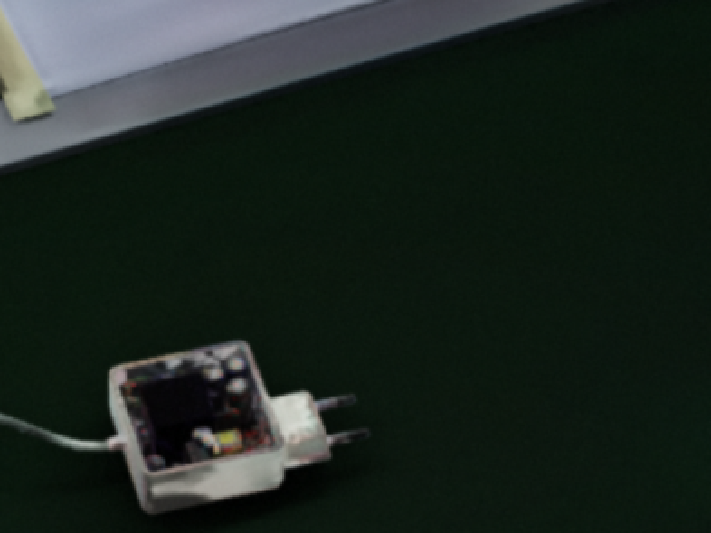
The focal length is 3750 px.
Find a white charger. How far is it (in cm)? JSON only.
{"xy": [170, 436], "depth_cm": 150.8}
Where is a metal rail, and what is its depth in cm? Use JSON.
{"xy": [348, 51], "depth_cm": 166.6}
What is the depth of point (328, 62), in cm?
166.2
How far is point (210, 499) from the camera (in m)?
1.510
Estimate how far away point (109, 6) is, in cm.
168.9
